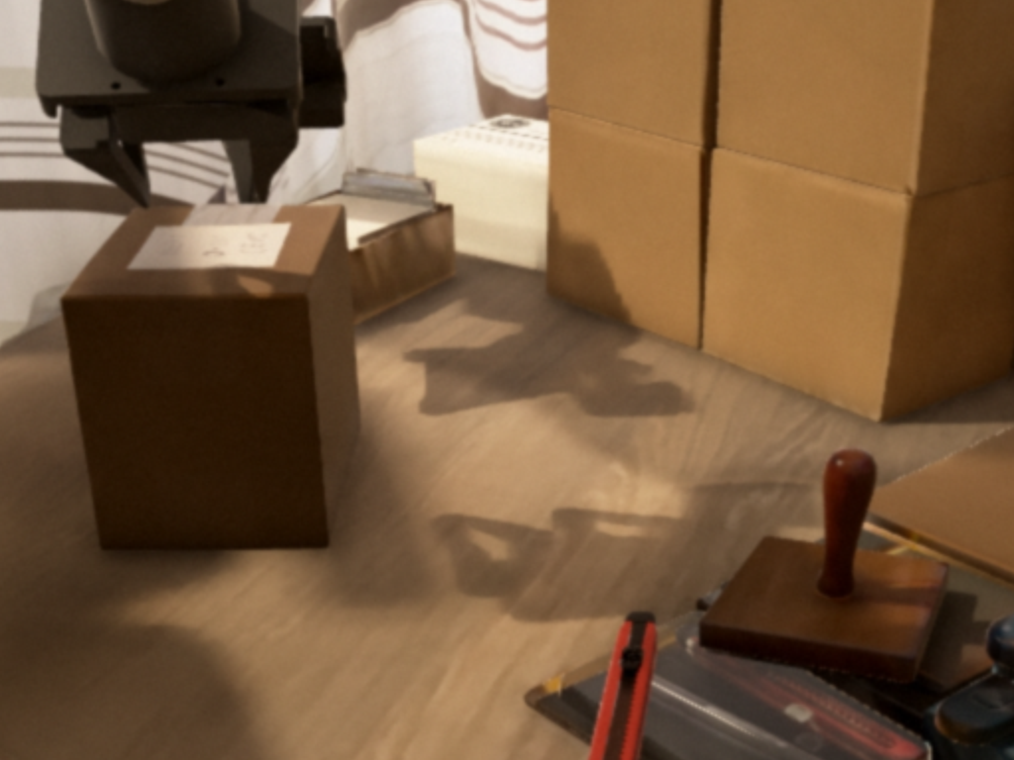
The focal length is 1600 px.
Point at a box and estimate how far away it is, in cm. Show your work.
Location: (603, 244)
Opposite edges: (618, 320), (633, 128)
Size in the image = sqrt((633 - 618)^2 + (320 - 128)^2) = 193 px
Physical size ≈ 12.6 cm
Depth = focal length * physical size / size in the image = 1600 * 12.6 / 193 = 104.5 cm
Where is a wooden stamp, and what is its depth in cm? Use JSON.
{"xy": [781, 580], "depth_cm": 66.0}
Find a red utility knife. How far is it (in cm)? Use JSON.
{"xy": [618, 701], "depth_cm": 61.2}
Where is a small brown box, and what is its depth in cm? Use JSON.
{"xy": [240, 406], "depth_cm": 72.9}
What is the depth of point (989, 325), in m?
0.91
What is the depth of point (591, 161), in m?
1.02
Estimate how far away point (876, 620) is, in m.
0.63
